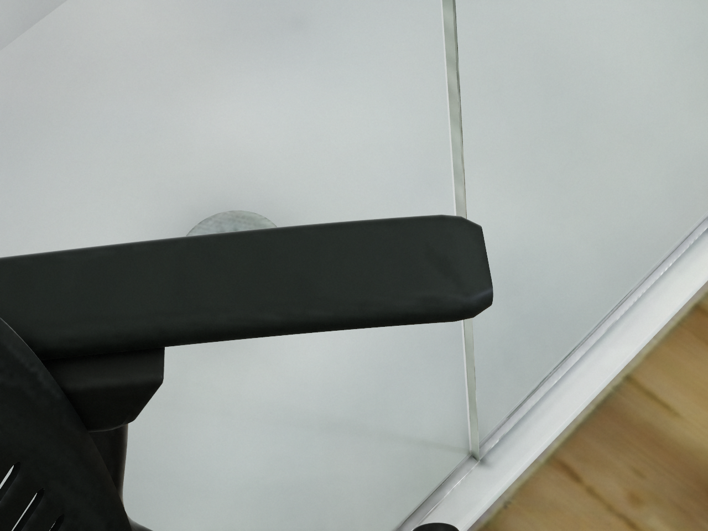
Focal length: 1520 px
| the point at <73, 343> depth estimate | 0.659 metres. |
| true distance the point at <369, 254> to the point at <444, 10> | 0.271 metres. |
| range to the point at <0, 283> | 0.679 metres. |
| sensor-to-point at <369, 254> distance | 0.667 metres. |
| distance from camera to the point at <682, 442> | 1.375 metres. |
| the point at <429, 246> z-depth | 0.669 metres. |
| the point at <623, 424> distance from viewpoint | 1.391 metres. |
